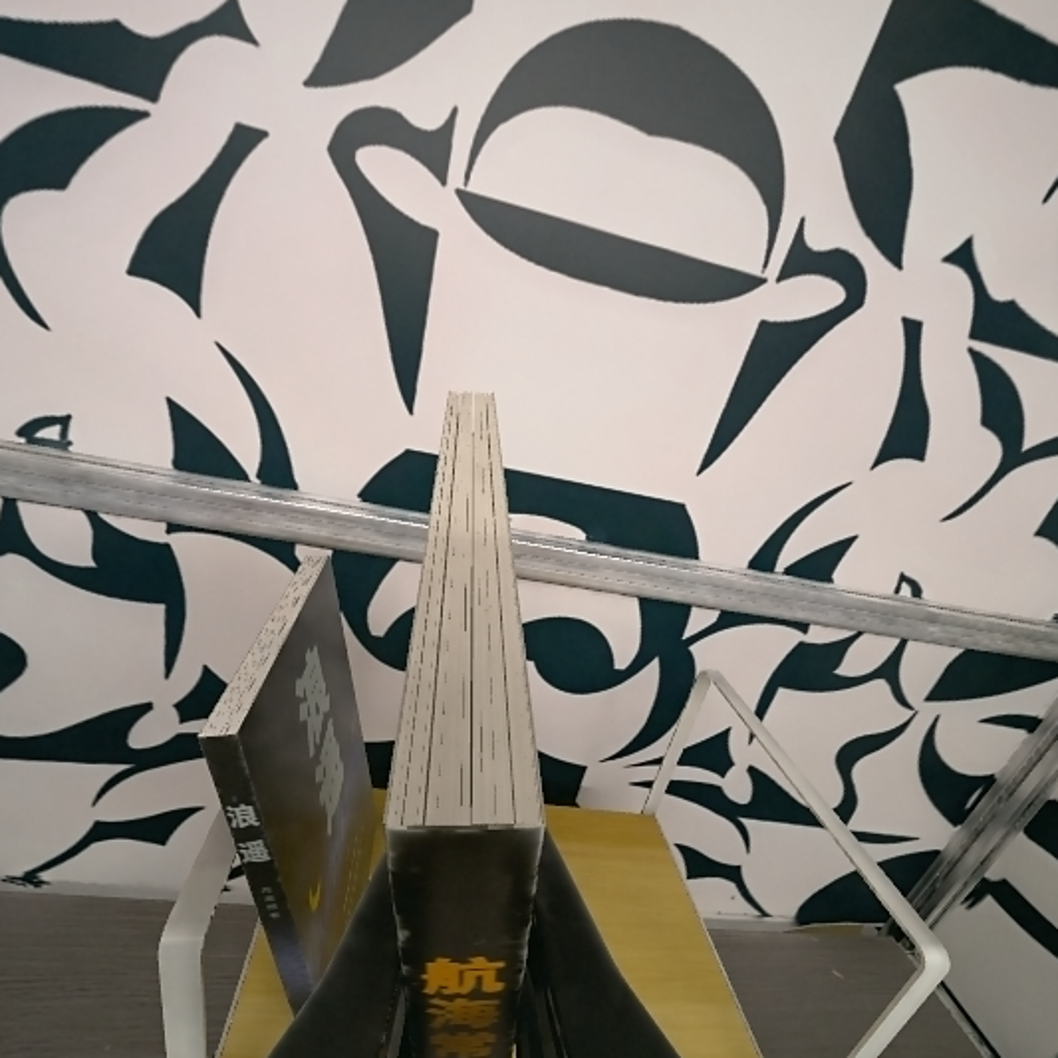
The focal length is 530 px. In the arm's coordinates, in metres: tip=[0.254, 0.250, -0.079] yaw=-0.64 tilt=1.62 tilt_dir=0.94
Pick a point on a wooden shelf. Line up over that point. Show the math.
Wooden shelf: pixel (725, 1055)
Where the gripper would land: (463, 859)
Error right in the picture: about 0.199 m
Error up in the picture: about 0.092 m (measured in the arm's xy plane; from this camera angle, the point appears below the landing spot)
Picture right, in the arm's axes = (cos(yaw), sin(yaw)) = (cos(-0.64), sin(-0.64)) = (0.802, -0.597)
Picture up, in the arm's axes = (-sin(yaw), cos(yaw)) = (0.597, 0.802)
Move = error right * picture right + error up * picture up = 0.199 * (0.802, -0.597) + 0.092 * (0.597, 0.802) = (0.215, -0.045) m
New position = tip + move = (0.254, 0.250) + (0.215, -0.045) = (0.469, 0.205) m
Distance to move = sqrt(0.215^2 + (-0.045)^2) = 0.220 m
Lined up before moving (within 0.02 m)? 0.220 >= 0.02, so no
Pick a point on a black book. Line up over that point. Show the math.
Black book: pixel (314, 878)
Where the gripper would land: (463, 859)
Error right in the picture: about -0.039 m
Error up in the picture: about 0.094 m (measured in the arm's xy plane; from this camera angle, the point appears below the landing spot)
Picture right, in the arm's axes = (cos(yaw), sin(yaw)) = (cos(-0.64), sin(-0.64)) = (0.802, -0.597)
Picture up, in the arm's axes = (-sin(yaw), cos(yaw)) = (0.597, 0.802)
Move = error right * picture right + error up * picture up = -0.039 * (0.802, -0.597) + 0.094 * (0.597, 0.802) = (0.025, 0.099) m
New position = tip + move = (0.254, 0.250) + (0.025, 0.099) = (0.279, 0.349) m
Distance to move = sqrt(0.025^2 + 0.099^2) = 0.102 m
Lined up before moving (within 0.02 m)? 0.102 >= 0.02, so no
